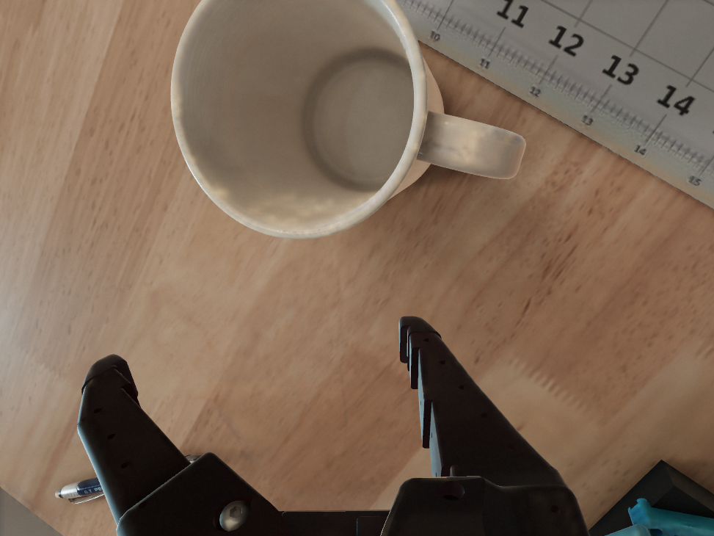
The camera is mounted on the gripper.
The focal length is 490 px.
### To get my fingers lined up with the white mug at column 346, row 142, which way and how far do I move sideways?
Roughly 8 mm to the left.

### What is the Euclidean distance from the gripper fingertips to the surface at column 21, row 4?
Approximately 278 mm.

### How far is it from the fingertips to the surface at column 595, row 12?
164 mm from the fingertips.

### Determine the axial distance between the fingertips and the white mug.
That'd be 117 mm.

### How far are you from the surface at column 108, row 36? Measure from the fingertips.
227 mm from the fingertips.

